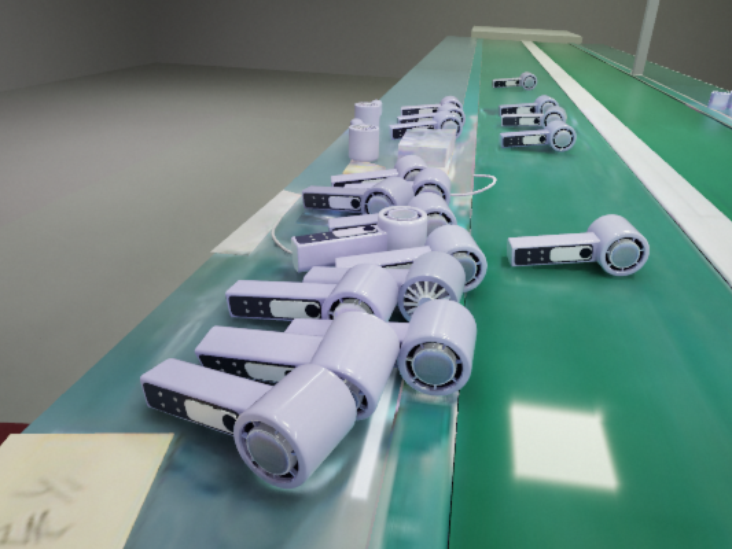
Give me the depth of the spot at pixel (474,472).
0.370 meters

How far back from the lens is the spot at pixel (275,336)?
0.433 meters

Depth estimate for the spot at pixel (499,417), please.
0.418 meters

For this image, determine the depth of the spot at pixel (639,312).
0.565 meters

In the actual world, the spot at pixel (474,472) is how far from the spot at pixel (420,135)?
0.834 meters

